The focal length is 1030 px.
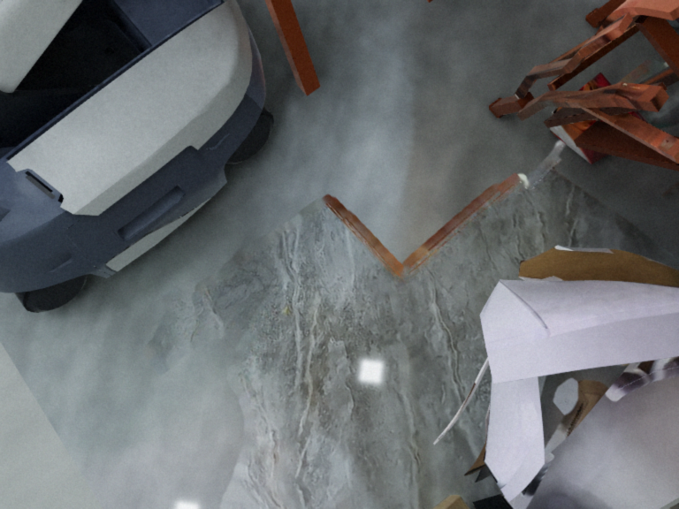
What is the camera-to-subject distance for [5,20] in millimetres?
1600

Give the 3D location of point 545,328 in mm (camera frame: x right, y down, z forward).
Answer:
(304, 109, 1524)

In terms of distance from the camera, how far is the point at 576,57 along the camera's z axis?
1.55 metres

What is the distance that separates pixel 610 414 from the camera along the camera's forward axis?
64.72 inches

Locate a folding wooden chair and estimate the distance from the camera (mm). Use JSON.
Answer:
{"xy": [629, 134], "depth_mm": 1530}

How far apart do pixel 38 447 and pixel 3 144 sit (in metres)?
0.58

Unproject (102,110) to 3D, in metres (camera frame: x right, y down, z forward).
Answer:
(-0.403, -0.246, 1.758)

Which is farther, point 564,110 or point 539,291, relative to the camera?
point 564,110

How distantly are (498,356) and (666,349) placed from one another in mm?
242

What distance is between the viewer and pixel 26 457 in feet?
6.43

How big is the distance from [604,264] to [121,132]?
83.1 centimetres

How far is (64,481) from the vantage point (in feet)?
6.34

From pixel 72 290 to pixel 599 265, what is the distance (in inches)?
38.97

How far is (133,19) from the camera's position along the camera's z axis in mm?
1980

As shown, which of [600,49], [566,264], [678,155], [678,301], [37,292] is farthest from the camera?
[37,292]

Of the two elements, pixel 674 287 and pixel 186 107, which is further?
pixel 186 107

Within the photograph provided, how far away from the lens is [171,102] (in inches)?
69.47

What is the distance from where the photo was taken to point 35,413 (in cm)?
198.7
